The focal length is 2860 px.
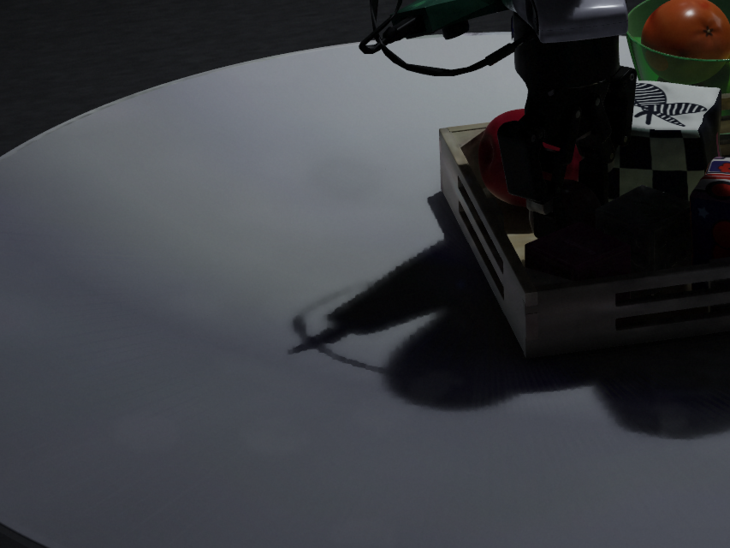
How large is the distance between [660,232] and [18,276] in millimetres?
480

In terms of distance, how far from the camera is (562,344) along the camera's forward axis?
78.47 inches

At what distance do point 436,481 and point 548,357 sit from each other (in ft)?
0.583

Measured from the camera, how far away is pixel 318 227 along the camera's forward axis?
7.183 feet

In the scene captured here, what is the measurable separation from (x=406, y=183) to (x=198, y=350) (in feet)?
0.979

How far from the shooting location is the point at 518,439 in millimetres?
1898

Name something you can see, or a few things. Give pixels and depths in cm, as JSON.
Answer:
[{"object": "wooden crate", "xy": [528, 300], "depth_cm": 197.1}]

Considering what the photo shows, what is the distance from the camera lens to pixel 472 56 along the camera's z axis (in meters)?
2.468

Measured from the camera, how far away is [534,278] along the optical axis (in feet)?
6.520

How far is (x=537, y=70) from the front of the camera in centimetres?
201.9

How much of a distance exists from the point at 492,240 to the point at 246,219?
0.236m

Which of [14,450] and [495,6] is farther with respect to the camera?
[495,6]

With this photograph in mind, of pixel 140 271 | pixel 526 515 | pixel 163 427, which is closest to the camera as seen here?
pixel 526 515

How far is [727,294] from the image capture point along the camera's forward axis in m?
2.000

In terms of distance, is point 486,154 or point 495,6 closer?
point 495,6

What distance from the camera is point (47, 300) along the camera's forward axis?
210.2 cm

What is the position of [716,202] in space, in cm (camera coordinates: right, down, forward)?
(24.8, -5.0, 201.4)

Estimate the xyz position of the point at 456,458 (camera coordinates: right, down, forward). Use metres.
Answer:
(0.060, 0.121, 1.880)
